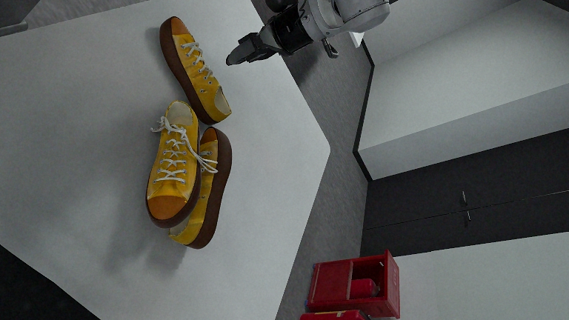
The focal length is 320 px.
Question: is the camera less than 200 cm away from the sneaker at pixel x=186, y=47
True or false?
Answer: True

Question: Say the depth of pixel x=307, y=281. Measure in centimetres. Tell me briefly.
Answer: Around 228.8 cm.

Question: Measure pixel x=141, y=231 to the sneaker at pixel x=186, y=47, straight line. Measure in centimetres. Tell me briefly.
Answer: That's roughly 38.1 cm.

Question: Need to know if pixel x=131, y=319 is further from the camera than pixel x=139, y=164. True or false?
Answer: False

Question: Under 30 cm from the camera, pixel x=72, y=110? True or false?
Answer: False

Question: is pixel x=29, y=101 behind pixel x=141, y=231 depth-wise
True or false?
Answer: False

Question: If I'm looking through this camera, how far away is pixel x=4, y=27 (centimetres)? Tell me briefly.
Answer: Pixel x=4, y=27 sits about 55.4 cm away.

